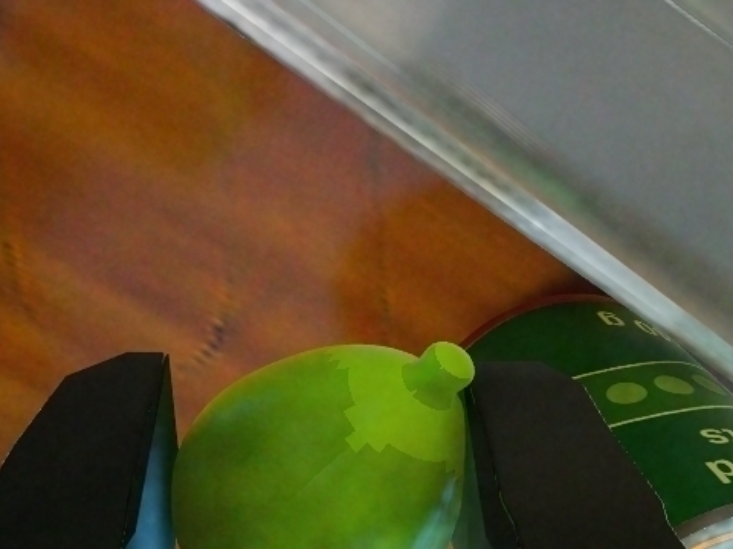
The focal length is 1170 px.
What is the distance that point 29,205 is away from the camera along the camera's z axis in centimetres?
21.8

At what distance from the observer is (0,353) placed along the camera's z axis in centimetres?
22.8

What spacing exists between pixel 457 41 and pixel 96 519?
0.064 meters

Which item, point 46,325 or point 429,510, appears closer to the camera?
point 429,510

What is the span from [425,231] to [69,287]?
7.2cm

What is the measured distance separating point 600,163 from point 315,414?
1.68 inches

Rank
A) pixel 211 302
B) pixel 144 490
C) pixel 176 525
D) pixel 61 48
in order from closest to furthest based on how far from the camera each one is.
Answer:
pixel 144 490 → pixel 176 525 → pixel 61 48 → pixel 211 302

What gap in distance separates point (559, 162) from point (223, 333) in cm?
11.8

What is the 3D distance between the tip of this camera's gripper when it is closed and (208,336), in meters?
0.094

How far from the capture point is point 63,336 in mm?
230

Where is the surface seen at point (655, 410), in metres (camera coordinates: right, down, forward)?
(0.051, 0.024, 0.208)

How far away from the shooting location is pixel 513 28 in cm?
13.0

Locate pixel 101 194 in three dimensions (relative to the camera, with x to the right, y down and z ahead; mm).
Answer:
(-50, -15, 221)

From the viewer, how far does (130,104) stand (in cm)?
21.6

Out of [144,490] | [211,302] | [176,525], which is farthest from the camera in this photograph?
[211,302]

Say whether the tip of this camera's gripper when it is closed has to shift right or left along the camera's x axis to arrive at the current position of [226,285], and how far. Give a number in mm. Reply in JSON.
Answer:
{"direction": "left", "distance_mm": 21}

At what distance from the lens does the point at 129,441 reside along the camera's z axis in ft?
0.403

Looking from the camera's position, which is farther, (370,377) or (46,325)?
(46,325)

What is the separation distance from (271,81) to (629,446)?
0.093m

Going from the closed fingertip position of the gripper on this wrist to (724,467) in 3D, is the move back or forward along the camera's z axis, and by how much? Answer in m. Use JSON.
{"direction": "forward", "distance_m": 0.044}

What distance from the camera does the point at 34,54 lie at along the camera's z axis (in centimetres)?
20.8

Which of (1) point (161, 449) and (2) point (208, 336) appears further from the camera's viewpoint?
(2) point (208, 336)

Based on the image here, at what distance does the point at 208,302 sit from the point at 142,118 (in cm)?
4.0

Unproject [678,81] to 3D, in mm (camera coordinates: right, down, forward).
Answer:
(34, -21, 130)

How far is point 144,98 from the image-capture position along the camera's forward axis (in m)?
0.216

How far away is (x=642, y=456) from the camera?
0.648 feet

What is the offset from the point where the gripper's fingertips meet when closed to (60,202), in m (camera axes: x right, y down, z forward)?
(-0.051, -0.033, 0.072)
